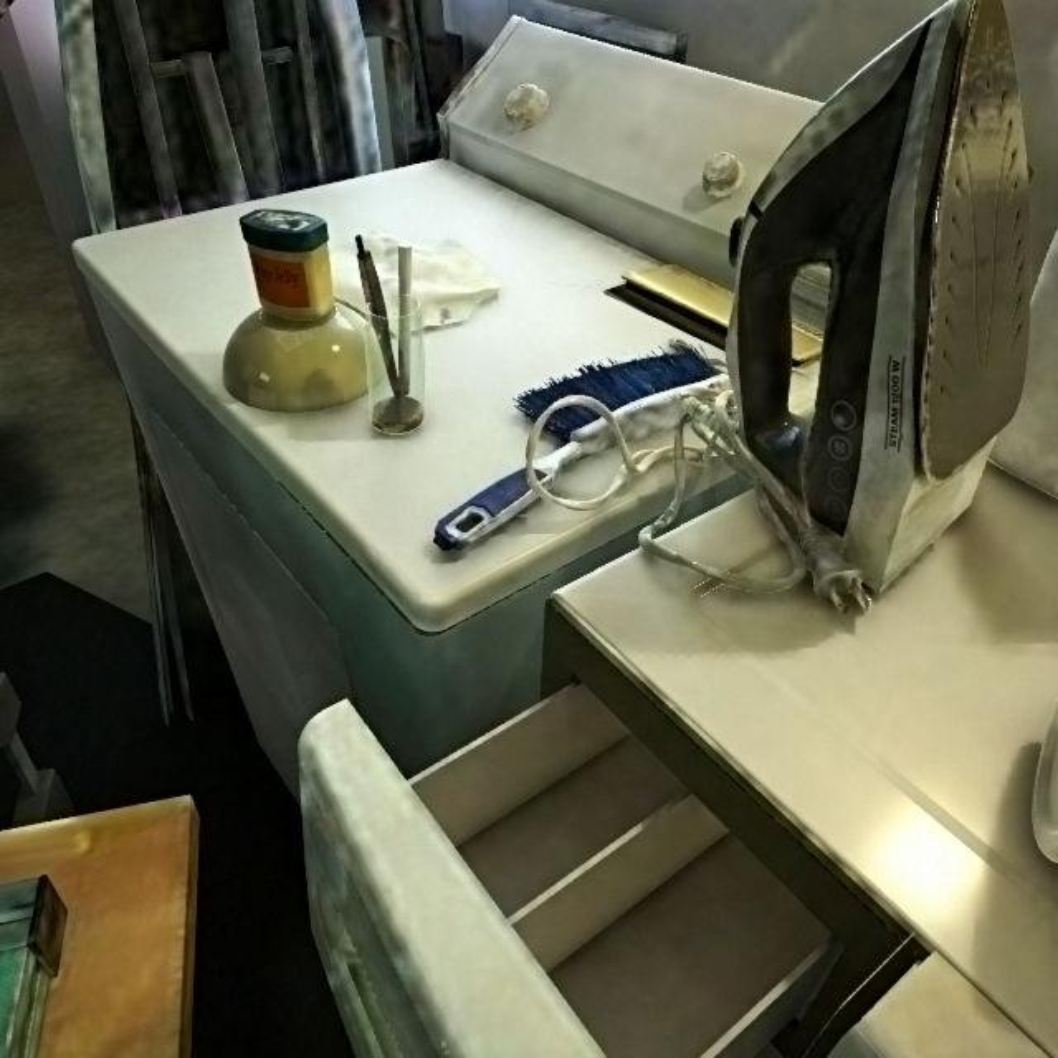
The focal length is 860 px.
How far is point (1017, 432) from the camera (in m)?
0.506
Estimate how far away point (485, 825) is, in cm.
46.9
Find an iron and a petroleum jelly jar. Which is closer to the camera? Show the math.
Iron: at (934, 316), depth ≈ 36.0 cm
Petroleum jelly jar: at (291, 280), depth ≈ 67.4 cm
Comparison: 36.0 < 67.4
Closer: iron
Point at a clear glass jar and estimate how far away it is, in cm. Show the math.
Pixel: (395, 402)
Edges: (365, 335), (423, 331)
Span in the image = sqrt((423 - 365)^2 + (335 - 331)^2) = 58 px
Physical span ≈ 4.2 cm
Depth = focal length * physical span / span in the image = 860 * 4.2 / 58 = 62.3 cm
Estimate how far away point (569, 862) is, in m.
0.457
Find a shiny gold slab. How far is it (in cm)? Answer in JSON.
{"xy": [665, 283], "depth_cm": 87.6}
